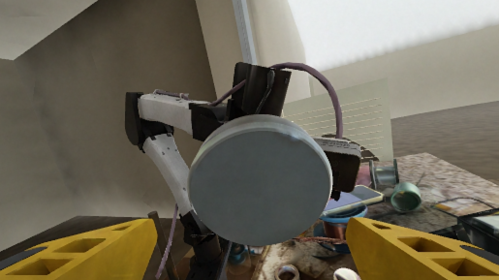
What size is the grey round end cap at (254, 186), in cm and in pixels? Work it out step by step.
Actual size ~ 7.7 cm
Edge pixels: (211, 230), (308, 133)
Size in pixels = sqrt((308 - 211)**2 + (230 - 133)**2) = 137 px
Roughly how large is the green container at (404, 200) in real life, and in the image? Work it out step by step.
Actual size ~ 8.2 cm
Edge pixels: (405, 182), (405, 211)
Size in pixels = 211 - 182 = 29 px
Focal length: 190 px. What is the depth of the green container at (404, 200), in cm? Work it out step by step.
Distance = focal length * actual size / size in pixels = 190 * 8.2 / 29 = 53.7 cm
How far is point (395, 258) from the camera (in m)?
0.06
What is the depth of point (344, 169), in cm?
16.9
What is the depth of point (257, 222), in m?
0.11
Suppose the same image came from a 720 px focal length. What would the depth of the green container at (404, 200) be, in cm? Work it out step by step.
Distance = focal length * actual size / size in pixels = 720 * 8.2 / 29 = 203.6 cm
